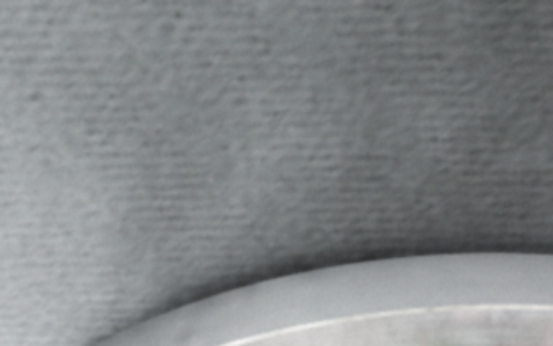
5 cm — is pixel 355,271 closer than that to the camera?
No.

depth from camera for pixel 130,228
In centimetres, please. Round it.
11

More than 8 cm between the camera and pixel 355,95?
Yes.

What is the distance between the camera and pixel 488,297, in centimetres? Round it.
11

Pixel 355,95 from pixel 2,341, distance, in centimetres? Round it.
5

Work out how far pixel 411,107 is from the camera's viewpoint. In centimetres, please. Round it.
10

